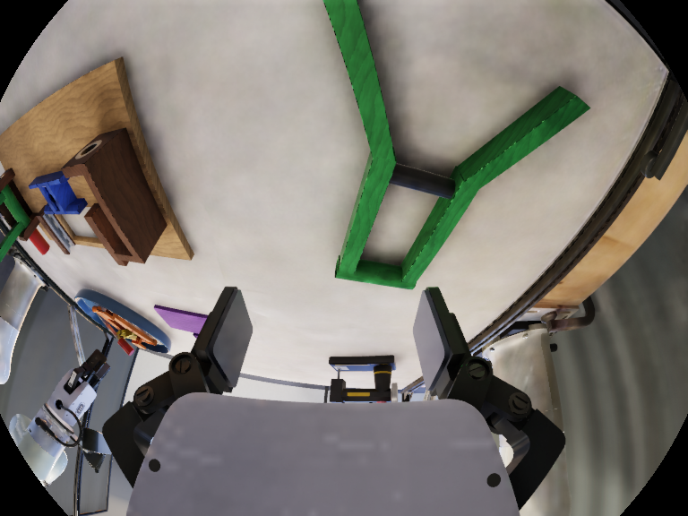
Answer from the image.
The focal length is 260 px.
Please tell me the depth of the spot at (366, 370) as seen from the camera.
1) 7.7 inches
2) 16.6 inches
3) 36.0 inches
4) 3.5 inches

2) 16.6 inches

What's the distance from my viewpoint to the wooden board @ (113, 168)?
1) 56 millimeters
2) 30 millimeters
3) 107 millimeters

3) 107 millimeters

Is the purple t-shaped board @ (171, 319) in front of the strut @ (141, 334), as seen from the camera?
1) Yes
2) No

1) Yes

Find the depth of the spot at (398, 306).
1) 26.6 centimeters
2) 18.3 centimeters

1) 26.6 centimeters

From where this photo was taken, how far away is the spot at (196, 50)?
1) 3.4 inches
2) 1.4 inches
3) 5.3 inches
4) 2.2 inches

1) 3.4 inches

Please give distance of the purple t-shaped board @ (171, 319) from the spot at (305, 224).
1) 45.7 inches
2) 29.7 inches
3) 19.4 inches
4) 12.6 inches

4) 12.6 inches

